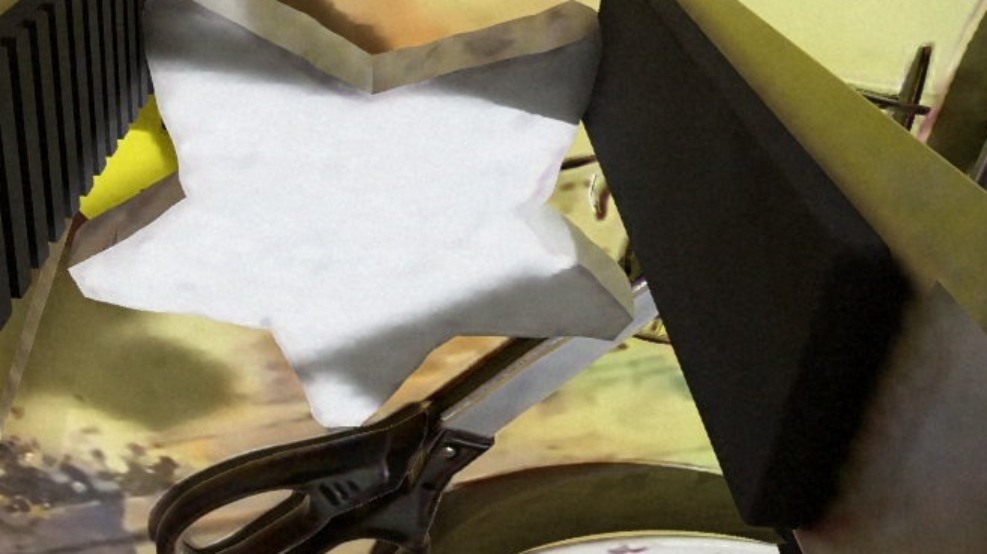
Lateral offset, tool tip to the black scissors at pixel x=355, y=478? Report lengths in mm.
That's 7 millimetres to the left.
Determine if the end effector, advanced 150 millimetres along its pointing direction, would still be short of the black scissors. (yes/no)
no
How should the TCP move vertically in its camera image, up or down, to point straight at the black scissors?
Move down in the image.
